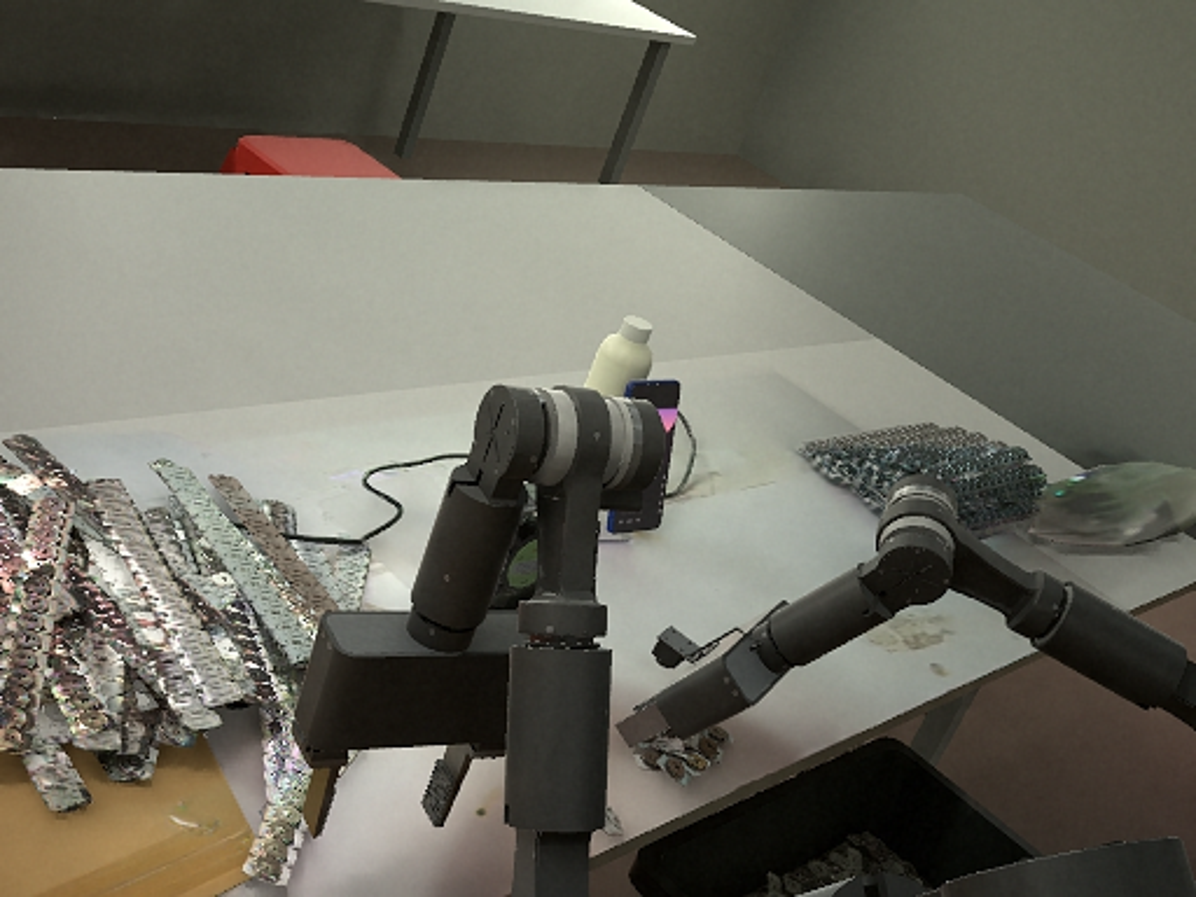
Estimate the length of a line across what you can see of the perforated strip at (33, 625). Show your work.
Real size ≈ 3.2 cm
Endpoints: (7, 620), (53, 629)
Apparent size = √((53 - 7)² + (629 - 620)²) = 47 px
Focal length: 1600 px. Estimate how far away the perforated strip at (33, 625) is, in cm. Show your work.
Distance from the camera = focal length · real size / apparent size = 1600 · 3.2 / 47 = 108.9 cm
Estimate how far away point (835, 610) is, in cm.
121.6
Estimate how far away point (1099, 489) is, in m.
2.24
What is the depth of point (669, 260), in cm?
253.9
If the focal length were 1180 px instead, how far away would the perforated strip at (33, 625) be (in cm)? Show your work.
Distance from the camera = focal length · real size / apparent size = 1180 · 3.2 / 47 = 80.3 cm
